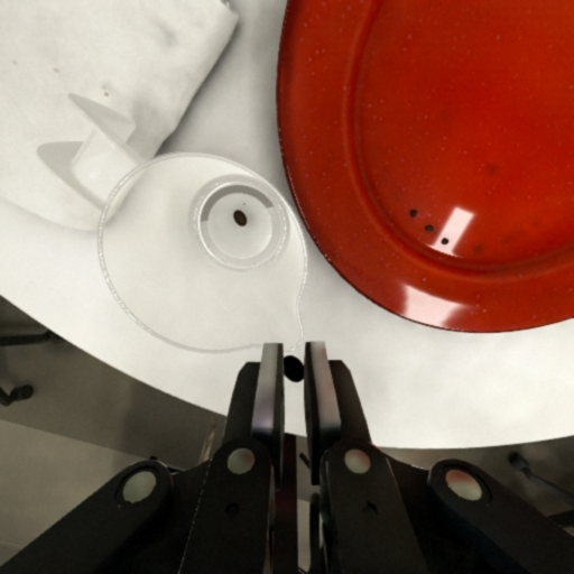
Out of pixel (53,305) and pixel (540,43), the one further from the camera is pixel (53,305).
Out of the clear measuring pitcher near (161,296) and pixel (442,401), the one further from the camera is pixel (442,401).
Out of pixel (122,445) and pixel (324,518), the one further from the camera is pixel (122,445).
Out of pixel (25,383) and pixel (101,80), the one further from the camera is pixel (25,383).
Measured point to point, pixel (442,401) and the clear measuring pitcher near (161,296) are 24.0 centimeters apart.
